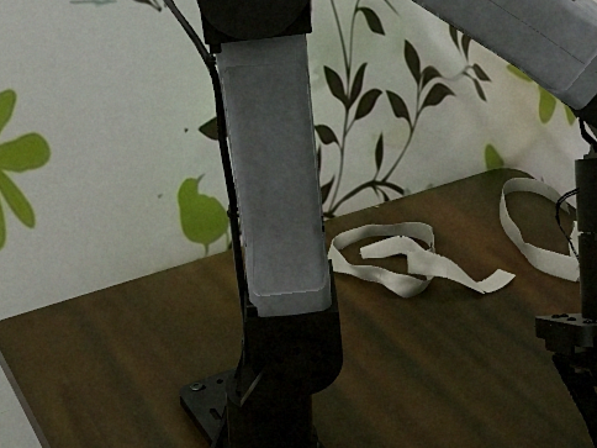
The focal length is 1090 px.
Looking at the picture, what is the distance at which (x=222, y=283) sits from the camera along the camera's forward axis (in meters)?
1.03

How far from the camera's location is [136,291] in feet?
3.36

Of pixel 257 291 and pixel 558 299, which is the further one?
pixel 558 299

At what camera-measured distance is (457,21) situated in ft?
2.06

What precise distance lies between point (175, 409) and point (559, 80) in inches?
16.33

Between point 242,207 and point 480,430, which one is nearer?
point 242,207

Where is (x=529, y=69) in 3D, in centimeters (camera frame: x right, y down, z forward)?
(13.7, -9.1, 64.3)

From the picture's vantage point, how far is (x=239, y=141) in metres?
0.66

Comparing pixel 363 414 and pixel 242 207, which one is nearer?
pixel 242 207

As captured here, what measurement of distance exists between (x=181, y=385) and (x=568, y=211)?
18.27 inches

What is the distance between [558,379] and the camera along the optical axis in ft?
2.95

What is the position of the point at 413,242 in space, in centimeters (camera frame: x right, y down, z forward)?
(11.2, 1.8, 105.9)

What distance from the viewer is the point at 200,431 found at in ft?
2.76

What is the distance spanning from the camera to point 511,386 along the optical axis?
35.11 inches

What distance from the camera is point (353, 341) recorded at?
3.117 feet

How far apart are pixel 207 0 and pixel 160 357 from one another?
0.42 metres

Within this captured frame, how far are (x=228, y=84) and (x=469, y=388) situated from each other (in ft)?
1.24
